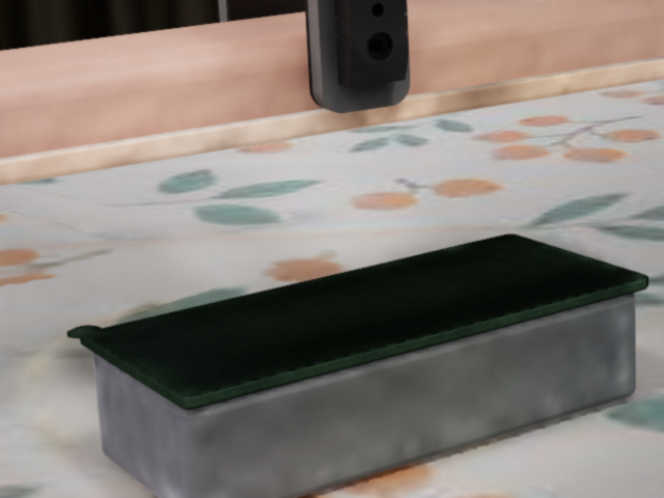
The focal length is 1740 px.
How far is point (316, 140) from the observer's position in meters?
0.653

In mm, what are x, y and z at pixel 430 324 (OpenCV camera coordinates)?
(20, 15, 353)

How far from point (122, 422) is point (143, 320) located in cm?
2.6

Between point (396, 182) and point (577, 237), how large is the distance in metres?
0.093

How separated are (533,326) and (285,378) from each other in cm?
5.9

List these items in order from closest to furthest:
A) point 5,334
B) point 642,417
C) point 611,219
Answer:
1. point 642,417
2. point 5,334
3. point 611,219

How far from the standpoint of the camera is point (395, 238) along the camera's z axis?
517 mm

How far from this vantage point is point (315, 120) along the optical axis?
387mm

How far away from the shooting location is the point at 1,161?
0.357 meters

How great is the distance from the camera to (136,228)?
0.544 meters

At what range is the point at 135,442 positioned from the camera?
34.6cm

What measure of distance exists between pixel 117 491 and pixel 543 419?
0.090 metres

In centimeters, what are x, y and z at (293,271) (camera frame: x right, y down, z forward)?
(-1.1, 0.6, 49.0)

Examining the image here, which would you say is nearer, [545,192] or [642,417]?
[642,417]

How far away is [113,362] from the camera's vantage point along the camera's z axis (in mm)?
347

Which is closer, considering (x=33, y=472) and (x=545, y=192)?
(x=33, y=472)

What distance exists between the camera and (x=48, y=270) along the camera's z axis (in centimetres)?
50.5
